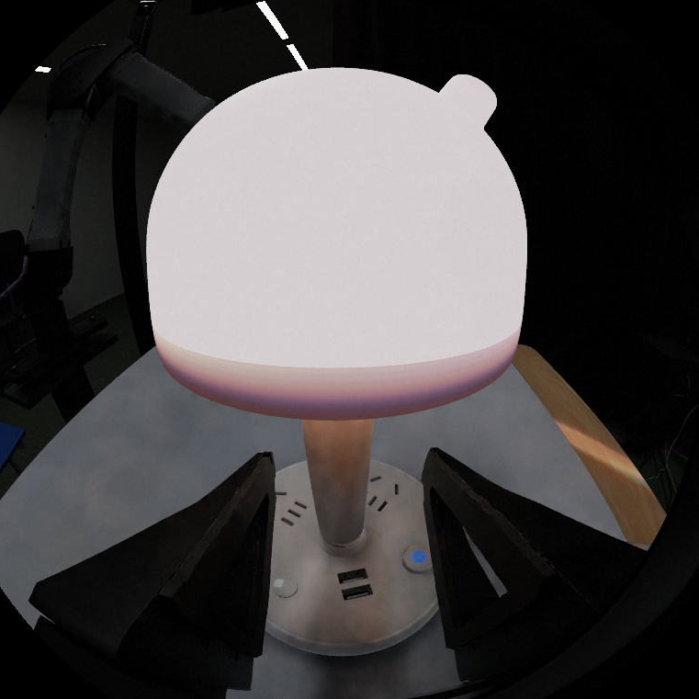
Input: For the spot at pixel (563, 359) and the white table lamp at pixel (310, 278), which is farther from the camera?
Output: spot at pixel (563, 359)
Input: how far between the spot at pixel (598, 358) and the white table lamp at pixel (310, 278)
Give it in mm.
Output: 1734
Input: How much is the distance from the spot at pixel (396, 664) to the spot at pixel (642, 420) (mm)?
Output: 1594
